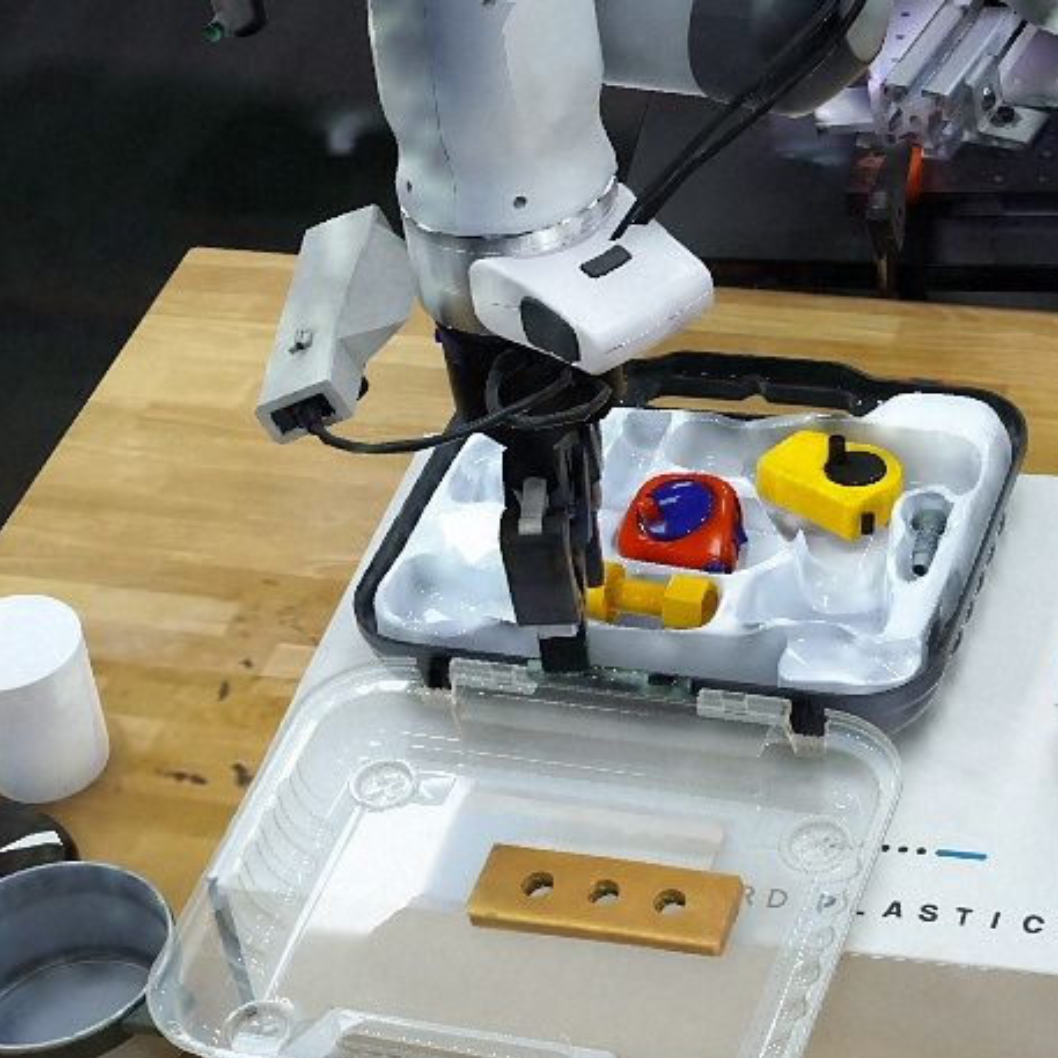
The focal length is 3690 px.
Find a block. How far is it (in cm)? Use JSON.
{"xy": [723, 892], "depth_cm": 159.2}
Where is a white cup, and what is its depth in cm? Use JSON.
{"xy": [17, 642], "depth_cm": 186.9}
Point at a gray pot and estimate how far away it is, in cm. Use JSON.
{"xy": [42, 968], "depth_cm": 180.4}
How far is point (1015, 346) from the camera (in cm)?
205.4
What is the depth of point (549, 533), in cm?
149.6
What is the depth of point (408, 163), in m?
1.45
